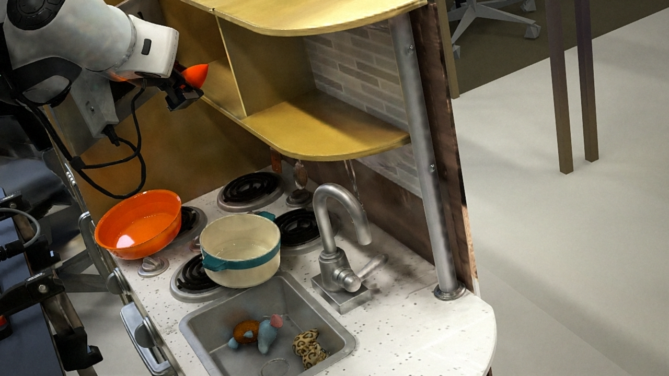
Depth to the white pot at pixel [256, 244], please.
A. 1.26 meters B. 1.83 meters C. 2.65 meters
A
Figure out whether the orange bowl at pixel [148, 231] or the faucet at pixel [327, 278] is nearer the camera.
A. the orange bowl B. the faucet
B
Guess how far pixel [387, 307] is from the lens.
A. 1.08 meters B. 1.97 meters
A
What depth would a depth sensor at the camera report for pixel [352, 92]?
A. 1.08 meters B. 1.96 meters
A
Of the two, pixel [338, 44] and pixel [577, 136], which one is farther back?
A. pixel [577, 136] B. pixel [338, 44]
A
Which one is closer up, pixel [369, 204] or pixel [228, 124]?
A. pixel [369, 204] B. pixel [228, 124]
A
